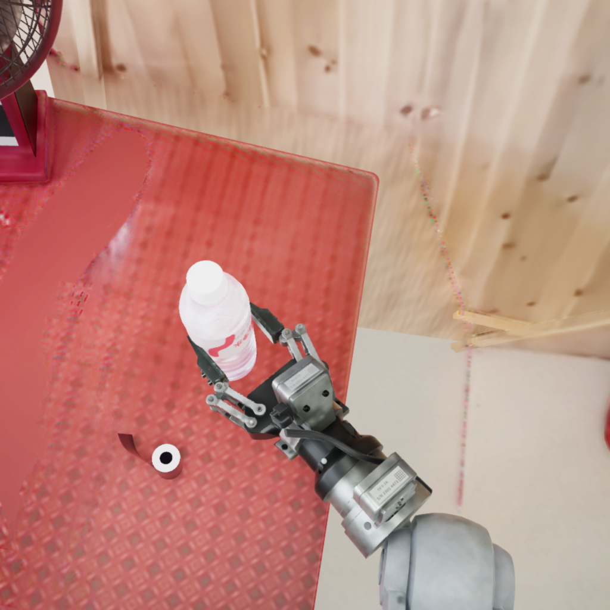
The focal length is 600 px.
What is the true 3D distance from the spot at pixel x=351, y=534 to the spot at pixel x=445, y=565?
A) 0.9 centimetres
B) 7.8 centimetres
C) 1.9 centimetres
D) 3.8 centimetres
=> B)
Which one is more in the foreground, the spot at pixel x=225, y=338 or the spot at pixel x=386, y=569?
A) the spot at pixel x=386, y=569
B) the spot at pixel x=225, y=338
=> A)
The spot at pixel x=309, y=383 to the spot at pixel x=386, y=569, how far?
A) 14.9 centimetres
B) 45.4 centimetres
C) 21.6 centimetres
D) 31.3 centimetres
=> A)
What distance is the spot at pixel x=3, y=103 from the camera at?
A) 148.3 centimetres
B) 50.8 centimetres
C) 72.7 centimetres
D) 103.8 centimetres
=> C)
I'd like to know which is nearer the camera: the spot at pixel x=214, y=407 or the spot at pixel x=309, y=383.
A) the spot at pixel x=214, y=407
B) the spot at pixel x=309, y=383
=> B)
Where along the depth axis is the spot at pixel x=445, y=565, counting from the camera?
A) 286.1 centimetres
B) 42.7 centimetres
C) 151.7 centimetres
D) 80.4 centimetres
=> B)
